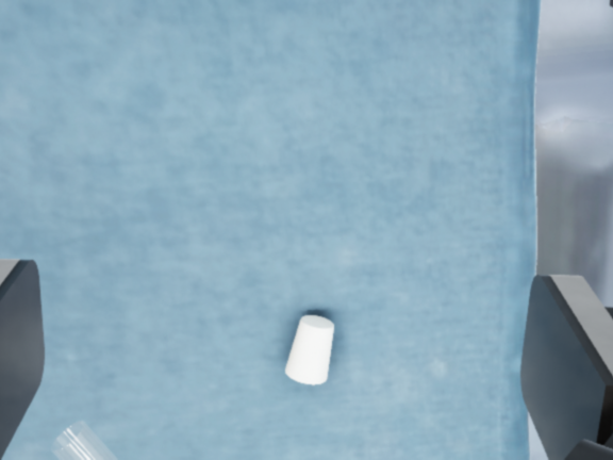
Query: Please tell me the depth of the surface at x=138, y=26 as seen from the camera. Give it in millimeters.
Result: 386 mm
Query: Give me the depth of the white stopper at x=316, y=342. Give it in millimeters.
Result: 422 mm
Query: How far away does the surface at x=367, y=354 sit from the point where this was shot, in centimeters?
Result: 44.4 cm
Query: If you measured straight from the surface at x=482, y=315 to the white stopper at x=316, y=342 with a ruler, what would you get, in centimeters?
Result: 8.0 cm
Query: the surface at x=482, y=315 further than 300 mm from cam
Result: yes
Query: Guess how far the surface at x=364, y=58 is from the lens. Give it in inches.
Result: 15.5 in
